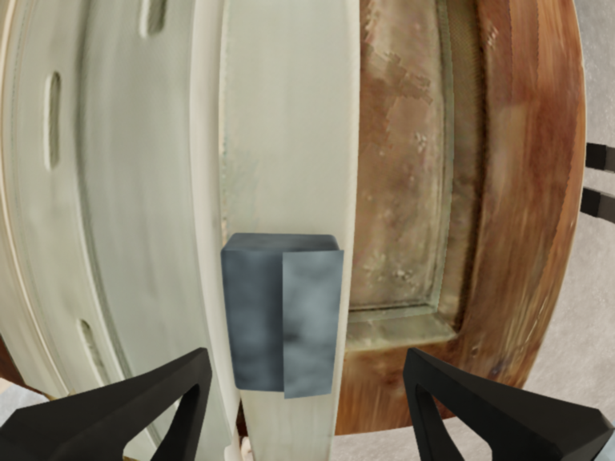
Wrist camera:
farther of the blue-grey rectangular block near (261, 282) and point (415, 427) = the blue-grey rectangular block near (261, 282)
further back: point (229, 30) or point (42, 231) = point (42, 231)
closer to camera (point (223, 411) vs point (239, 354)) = point (239, 354)
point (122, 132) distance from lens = 5.1 in
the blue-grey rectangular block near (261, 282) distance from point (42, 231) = 6.1 in
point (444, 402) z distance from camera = 2.8 in
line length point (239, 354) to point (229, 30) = 6.1 in
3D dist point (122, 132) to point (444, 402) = 6.9 in
